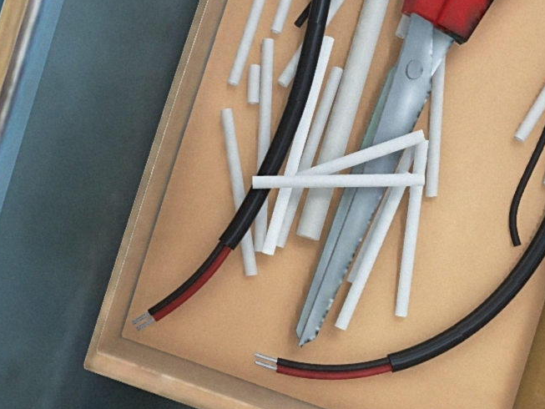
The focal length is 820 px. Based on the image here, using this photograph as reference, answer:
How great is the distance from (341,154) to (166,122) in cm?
7.0

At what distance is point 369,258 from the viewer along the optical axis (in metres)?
0.245

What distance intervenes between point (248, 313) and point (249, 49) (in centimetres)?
8.1

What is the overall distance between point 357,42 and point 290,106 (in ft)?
0.095

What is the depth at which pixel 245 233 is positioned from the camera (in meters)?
0.243

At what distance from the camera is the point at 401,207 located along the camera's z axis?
25.4 cm

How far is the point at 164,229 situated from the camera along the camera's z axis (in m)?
0.249

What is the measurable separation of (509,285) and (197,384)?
105 millimetres

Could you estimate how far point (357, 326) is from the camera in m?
0.250

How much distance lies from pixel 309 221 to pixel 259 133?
0.102 feet

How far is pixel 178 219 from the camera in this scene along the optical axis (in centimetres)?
25.0

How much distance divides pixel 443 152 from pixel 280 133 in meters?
0.052

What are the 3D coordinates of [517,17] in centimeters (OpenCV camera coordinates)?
(7.7, -5.9, 26.1)

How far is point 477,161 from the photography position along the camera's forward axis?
0.842 ft

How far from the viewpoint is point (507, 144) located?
257 millimetres

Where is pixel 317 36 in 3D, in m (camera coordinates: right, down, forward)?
(0.013, -0.050, 0.247)

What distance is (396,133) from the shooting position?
0.801ft

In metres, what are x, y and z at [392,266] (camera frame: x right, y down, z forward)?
(0.037, 0.019, 0.253)
